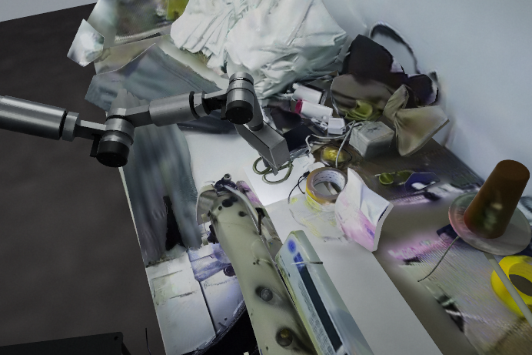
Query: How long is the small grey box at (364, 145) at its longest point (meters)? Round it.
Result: 0.13m.
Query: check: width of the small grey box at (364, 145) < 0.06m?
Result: No.
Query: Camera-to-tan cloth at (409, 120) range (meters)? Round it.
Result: 1.13m.
